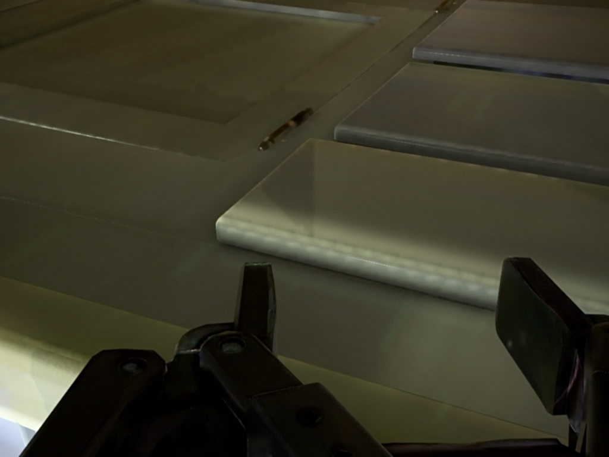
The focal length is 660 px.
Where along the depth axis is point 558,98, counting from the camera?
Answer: Approximately 45.6 centimetres.
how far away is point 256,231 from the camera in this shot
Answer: Approximately 30.6 centimetres.
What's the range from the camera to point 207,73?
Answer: Approximately 56.6 centimetres.
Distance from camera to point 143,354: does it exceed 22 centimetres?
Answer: Nope.
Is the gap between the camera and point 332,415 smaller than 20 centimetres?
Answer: Yep.
